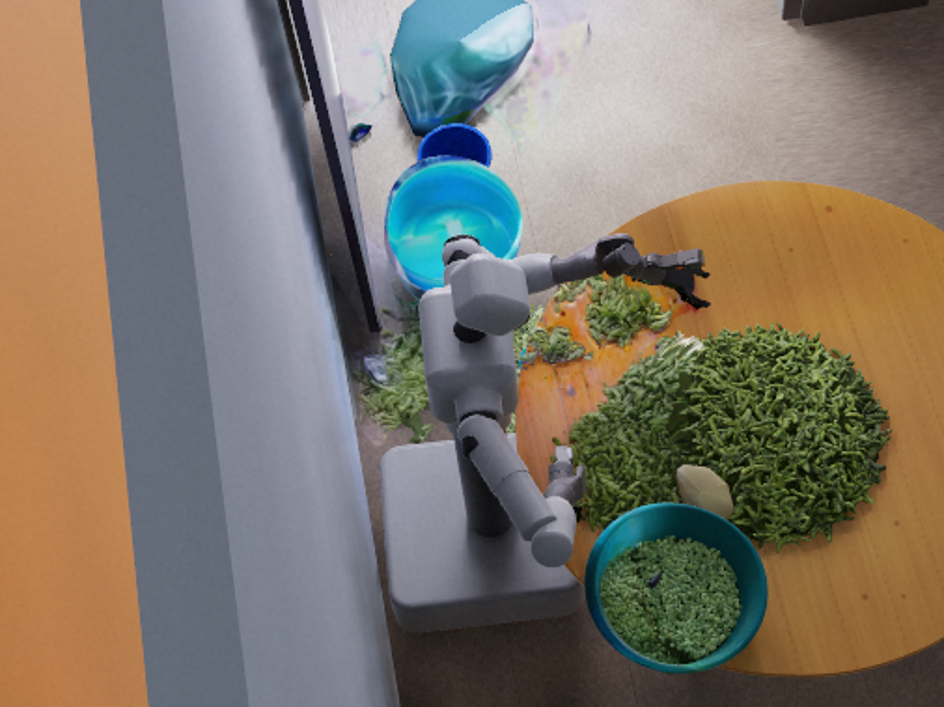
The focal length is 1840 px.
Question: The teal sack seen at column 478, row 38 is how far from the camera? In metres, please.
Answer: 5.79

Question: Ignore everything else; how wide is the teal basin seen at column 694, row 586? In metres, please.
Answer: 0.42

